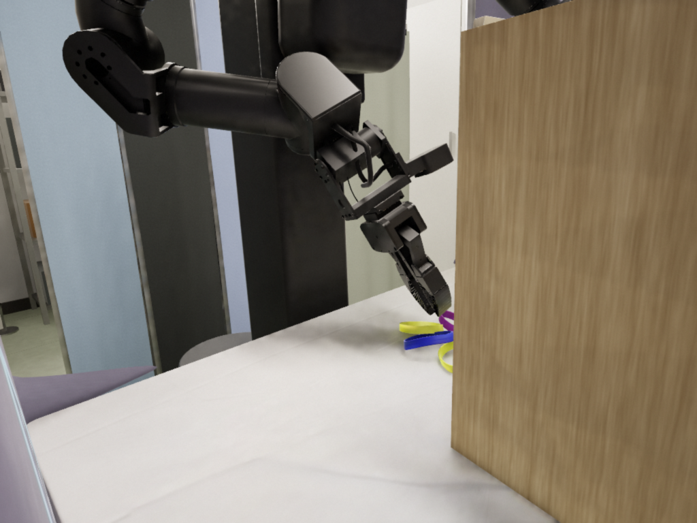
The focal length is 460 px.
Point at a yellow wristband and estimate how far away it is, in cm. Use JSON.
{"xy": [410, 326], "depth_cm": 67.4}
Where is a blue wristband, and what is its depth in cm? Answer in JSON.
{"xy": [414, 342], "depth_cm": 62.3}
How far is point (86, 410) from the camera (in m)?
0.535
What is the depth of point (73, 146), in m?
1.360
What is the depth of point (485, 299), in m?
0.378
